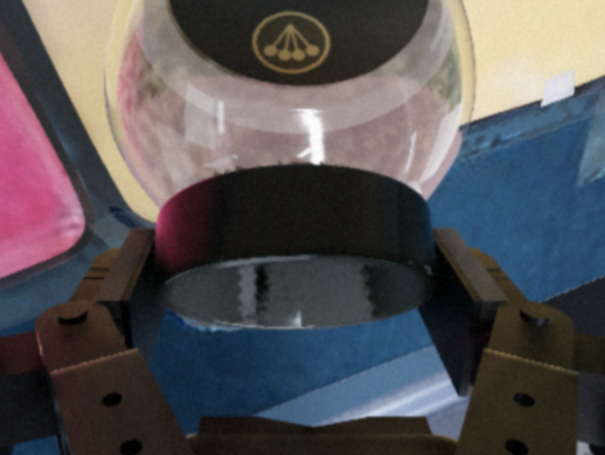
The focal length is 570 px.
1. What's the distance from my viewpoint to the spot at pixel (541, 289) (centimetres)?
I'd say 45.1 cm.
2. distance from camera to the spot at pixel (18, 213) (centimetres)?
Roughly 24.7 cm from the viewpoint.
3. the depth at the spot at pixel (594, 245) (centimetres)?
It's about 43.8 cm away.
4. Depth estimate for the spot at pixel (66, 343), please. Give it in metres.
About 0.089 m from the camera.
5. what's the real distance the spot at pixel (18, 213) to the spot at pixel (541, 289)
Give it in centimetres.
Roughly 37.5 cm in a straight line.
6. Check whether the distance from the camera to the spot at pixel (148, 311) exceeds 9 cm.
Yes
